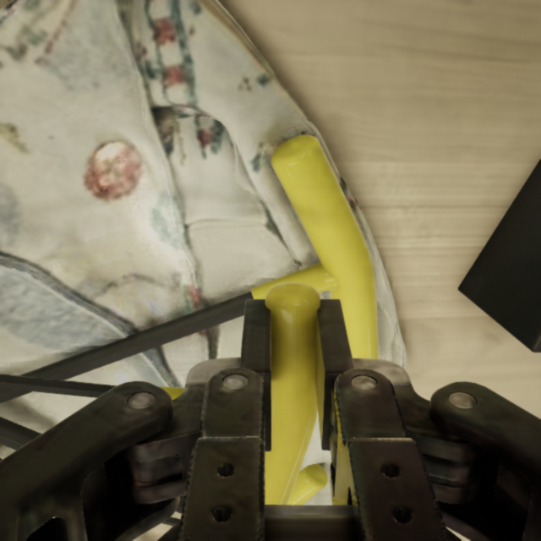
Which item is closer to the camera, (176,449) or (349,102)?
(176,449)

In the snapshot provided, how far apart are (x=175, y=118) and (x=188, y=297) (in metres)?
0.085

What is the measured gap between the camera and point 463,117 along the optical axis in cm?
24.3

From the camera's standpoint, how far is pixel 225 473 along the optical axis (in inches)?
3.81

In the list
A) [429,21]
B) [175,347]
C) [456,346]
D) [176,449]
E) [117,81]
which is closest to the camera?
[176,449]

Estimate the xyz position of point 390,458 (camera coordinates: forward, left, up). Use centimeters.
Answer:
(9.7, -1.9, -3.0)

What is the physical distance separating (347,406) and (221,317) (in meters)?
0.148

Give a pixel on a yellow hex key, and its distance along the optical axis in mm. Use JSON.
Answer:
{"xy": [341, 257], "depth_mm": 247}

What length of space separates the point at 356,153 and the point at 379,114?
18 millimetres

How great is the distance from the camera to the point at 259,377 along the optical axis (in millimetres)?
125

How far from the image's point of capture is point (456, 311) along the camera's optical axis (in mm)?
305

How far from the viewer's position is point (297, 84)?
0.739 feet

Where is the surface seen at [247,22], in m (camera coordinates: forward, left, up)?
(0.210, 0.008, 0.085)

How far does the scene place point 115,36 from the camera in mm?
184

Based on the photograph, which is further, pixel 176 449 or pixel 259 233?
pixel 259 233

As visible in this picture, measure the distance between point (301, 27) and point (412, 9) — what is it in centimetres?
4.0

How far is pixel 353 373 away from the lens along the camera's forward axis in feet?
0.417

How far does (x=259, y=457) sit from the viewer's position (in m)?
0.098
